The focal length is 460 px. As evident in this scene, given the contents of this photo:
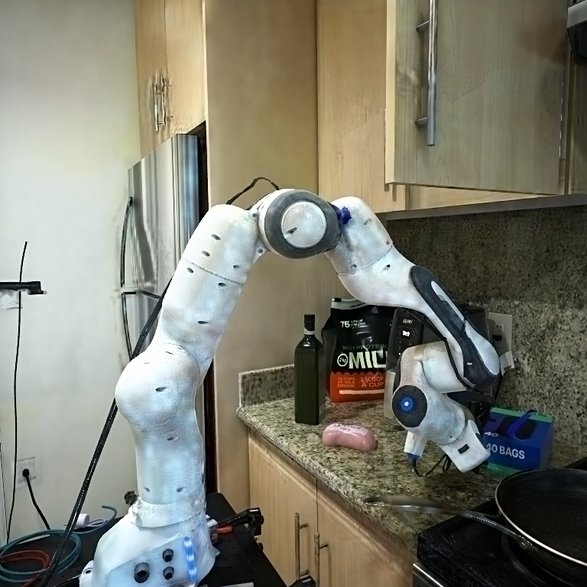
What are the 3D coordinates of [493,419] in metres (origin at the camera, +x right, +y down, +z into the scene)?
(0.439, 0.278, 1.022)

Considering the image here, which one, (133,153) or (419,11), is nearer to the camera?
(419,11)

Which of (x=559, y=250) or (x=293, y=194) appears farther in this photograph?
(x=559, y=250)

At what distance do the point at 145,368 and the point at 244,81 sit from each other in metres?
1.031

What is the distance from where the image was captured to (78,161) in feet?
6.613

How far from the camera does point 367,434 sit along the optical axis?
114.7 centimetres

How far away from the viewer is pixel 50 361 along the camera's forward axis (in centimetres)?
202.5

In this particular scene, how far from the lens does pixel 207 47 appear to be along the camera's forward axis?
131.6 cm

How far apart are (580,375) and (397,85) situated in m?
0.883

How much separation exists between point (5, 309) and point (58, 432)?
584 mm

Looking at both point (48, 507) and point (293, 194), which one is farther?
point (48, 507)

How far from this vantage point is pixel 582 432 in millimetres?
1138

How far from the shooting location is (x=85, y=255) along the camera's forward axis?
2.060m

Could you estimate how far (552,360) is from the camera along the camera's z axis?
1.192 metres

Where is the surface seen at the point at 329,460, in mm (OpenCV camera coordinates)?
(84, 389, 1082)

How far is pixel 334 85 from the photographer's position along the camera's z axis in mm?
1427

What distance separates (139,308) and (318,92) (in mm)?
1070
